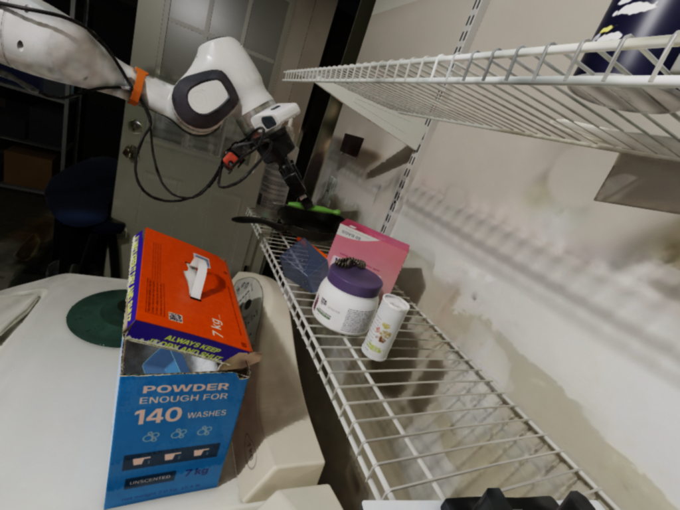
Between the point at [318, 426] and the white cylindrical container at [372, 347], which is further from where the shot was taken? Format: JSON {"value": "point at [318, 426]"}
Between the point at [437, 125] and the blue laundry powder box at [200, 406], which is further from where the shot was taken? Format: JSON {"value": "point at [437, 125]"}
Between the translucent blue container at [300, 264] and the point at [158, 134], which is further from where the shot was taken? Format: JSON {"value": "point at [158, 134]"}
